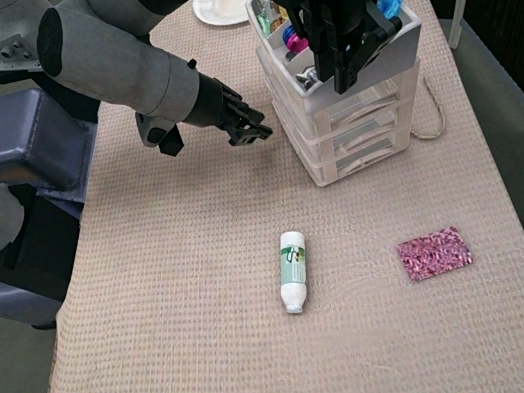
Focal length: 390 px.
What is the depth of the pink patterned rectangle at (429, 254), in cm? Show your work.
Physical size ≈ 8.7 cm
Edges: (403, 264), (464, 243)
Size in pixels = √((464 - 403)² + (264 - 243)²) = 65 px
Depth = focal length · physical size / size in pixels = 390 · 8.7 / 65 = 52.2 cm
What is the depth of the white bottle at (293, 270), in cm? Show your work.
Physical size ≈ 10.8 cm
Edges: (293, 231), (293, 307)
Size in pixels = 307 - 231 = 76 px
Depth = focal length · physical size / size in pixels = 390 · 10.8 / 76 = 55.4 cm
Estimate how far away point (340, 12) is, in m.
0.315
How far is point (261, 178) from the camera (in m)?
0.673
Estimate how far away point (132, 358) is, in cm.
58.4
